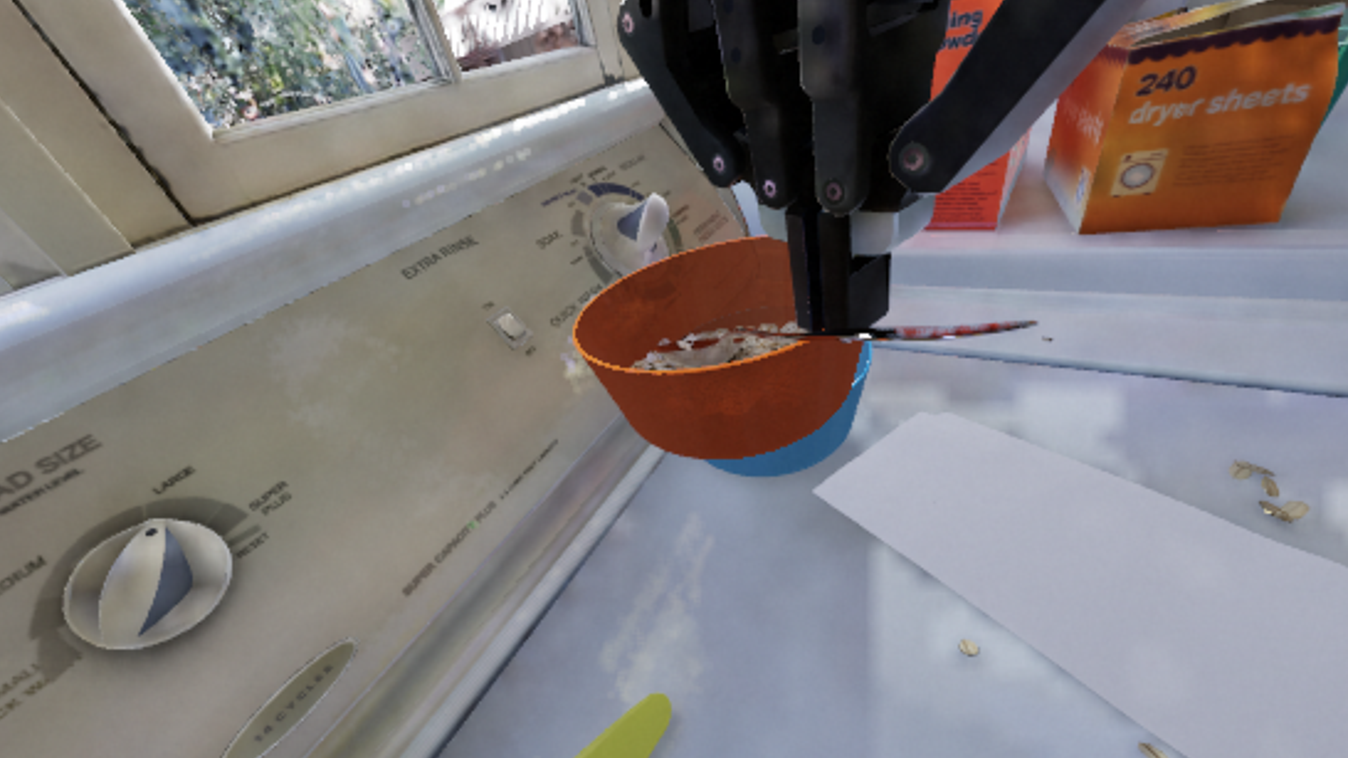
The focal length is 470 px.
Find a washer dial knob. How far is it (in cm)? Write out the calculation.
Location: (645, 220)
Opposite edges: (595, 242), (663, 231)
Span in the image = √((663 - 595)² + (242 - 231)²) = 69 px
Actual span ≈ 4.6 cm
Distance from the camera = focal length × actual span / span in the image = 470 × 4.6 / 69 = 31.3 cm
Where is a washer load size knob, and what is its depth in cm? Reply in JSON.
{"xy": [139, 586], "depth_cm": 13.8}
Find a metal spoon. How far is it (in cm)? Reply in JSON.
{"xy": [717, 354], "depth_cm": 18.7}
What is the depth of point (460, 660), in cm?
21.2
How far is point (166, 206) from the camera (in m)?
0.354
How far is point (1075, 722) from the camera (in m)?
0.143
